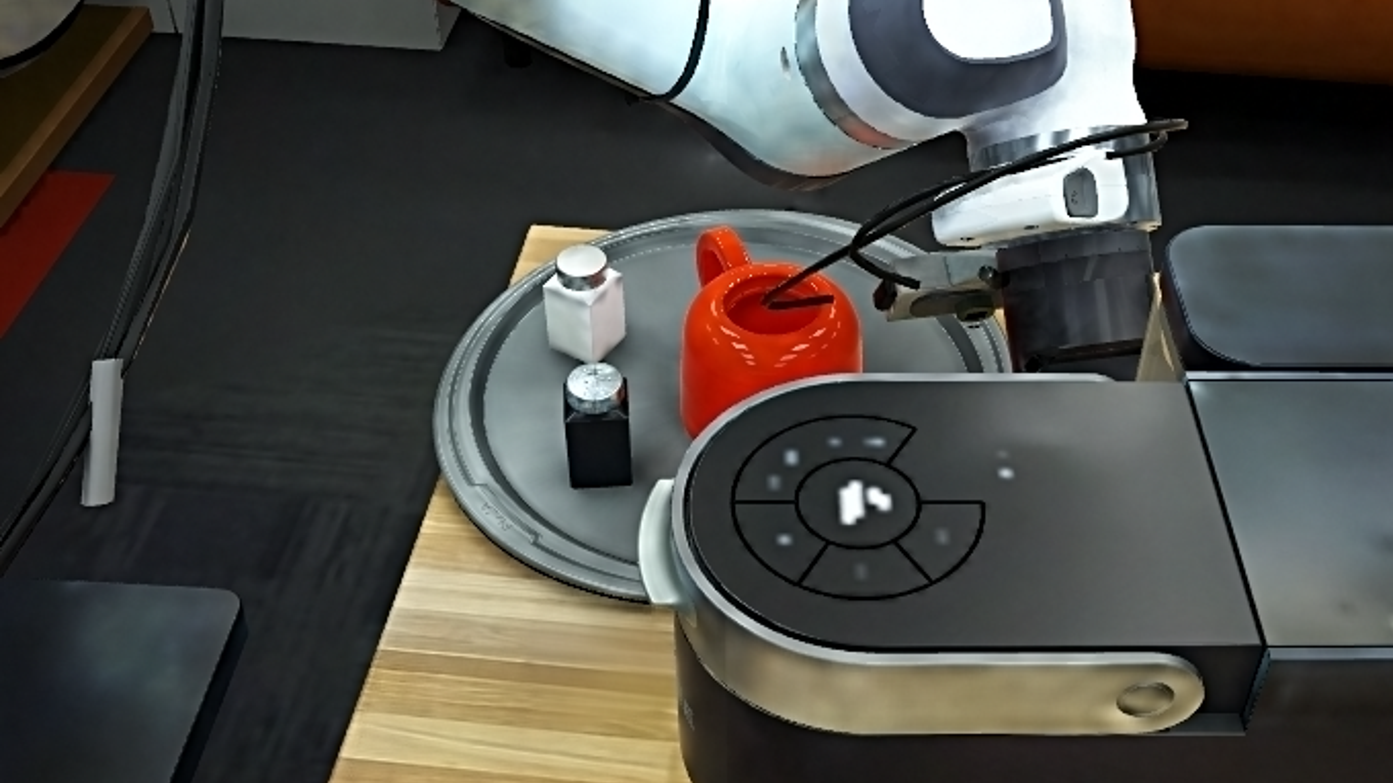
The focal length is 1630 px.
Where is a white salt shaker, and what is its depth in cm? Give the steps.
Pixel: (582, 333)
Edges: (545, 306), (622, 300)
Size in pixels = sqrt((622 - 545)^2 + (306 - 300)^2) = 77 px
Actual size ≈ 4.6 cm
Distance from the camera = focal length * actual size / size in pixels = 1630 * 4.6 / 77 = 97.4 cm
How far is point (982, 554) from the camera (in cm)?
47.7
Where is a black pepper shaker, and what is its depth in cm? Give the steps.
Pixel: (597, 443)
Edges: (593, 362), (600, 487)
Size in pixels = sqrt((600 - 593)^2 + (487 - 362)^2) = 125 px
Actual size ≈ 7.3 cm
Distance from the camera = focal length * actual size / size in pixels = 1630 * 7.3 / 125 = 95.2 cm
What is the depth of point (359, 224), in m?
2.316
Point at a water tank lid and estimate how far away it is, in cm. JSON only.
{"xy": [1301, 285], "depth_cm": 57.4}
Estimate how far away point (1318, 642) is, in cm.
45.5
